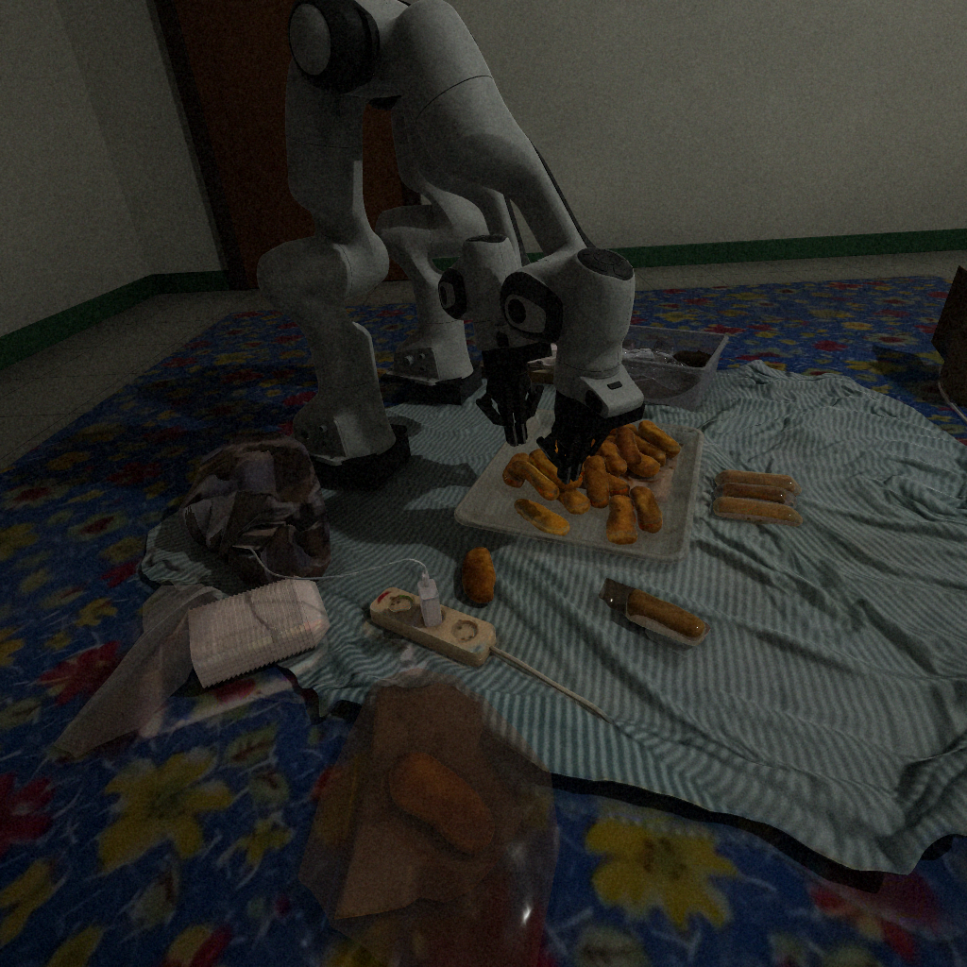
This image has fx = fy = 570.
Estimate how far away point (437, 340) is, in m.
1.358
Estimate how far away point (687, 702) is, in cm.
65.2
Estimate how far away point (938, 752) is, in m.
0.594
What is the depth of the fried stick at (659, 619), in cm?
71.5
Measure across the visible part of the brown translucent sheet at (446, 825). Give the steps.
Real span ≈ 24.2 cm
Opposite edges: (319, 801), (559, 848)
Span in the image = √((559 - 319)² + (848 - 801)²) = 245 px
